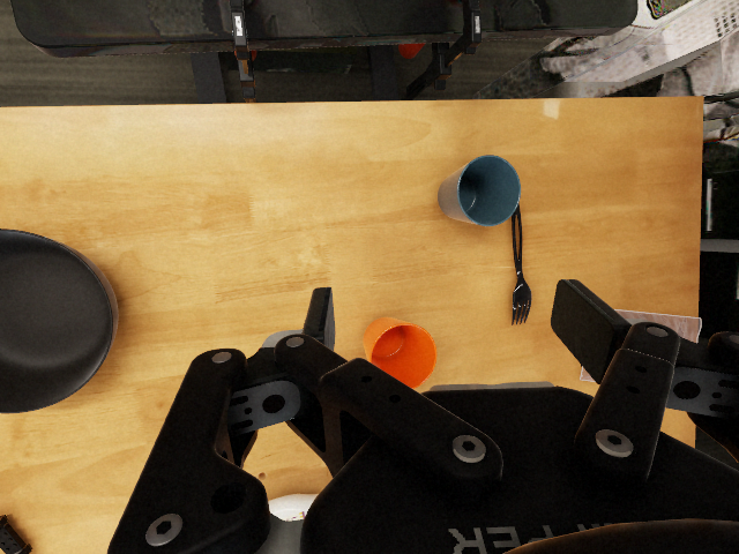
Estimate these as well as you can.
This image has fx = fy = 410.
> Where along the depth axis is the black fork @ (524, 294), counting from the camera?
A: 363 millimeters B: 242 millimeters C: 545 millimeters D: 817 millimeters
C
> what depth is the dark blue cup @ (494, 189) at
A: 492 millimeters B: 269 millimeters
A
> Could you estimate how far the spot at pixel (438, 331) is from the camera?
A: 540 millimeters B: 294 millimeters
A
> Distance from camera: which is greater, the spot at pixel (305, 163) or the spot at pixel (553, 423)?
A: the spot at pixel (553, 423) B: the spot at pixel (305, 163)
B
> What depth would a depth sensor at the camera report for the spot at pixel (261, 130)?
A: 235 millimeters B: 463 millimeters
B
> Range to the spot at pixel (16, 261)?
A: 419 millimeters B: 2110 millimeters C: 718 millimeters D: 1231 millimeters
A
